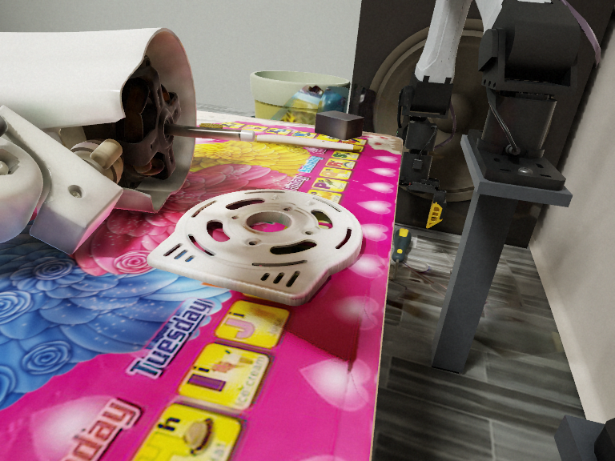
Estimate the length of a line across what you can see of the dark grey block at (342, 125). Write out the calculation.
Physical size ~ 6.2 cm
Edge pixels: (315, 120), (362, 130)
Size in pixels = sqrt((362 - 315)**2 + (130 - 120)**2) = 48 px
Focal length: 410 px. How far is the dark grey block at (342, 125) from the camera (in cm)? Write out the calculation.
Depth = focal length * physical size / size in pixels = 410 * 6.2 / 48 = 53.0 cm
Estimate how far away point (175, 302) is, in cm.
19.9
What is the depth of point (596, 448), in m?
0.136
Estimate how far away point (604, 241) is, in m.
0.635
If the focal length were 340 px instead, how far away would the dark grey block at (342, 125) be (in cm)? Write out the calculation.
Depth = focal length * physical size / size in pixels = 340 * 6.2 / 48 = 43.9 cm
